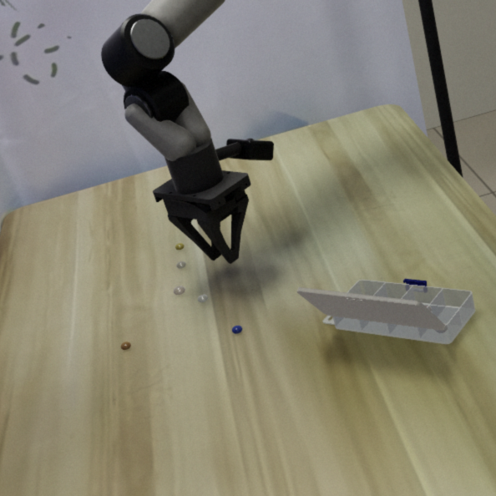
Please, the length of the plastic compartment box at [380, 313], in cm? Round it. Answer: 17cm
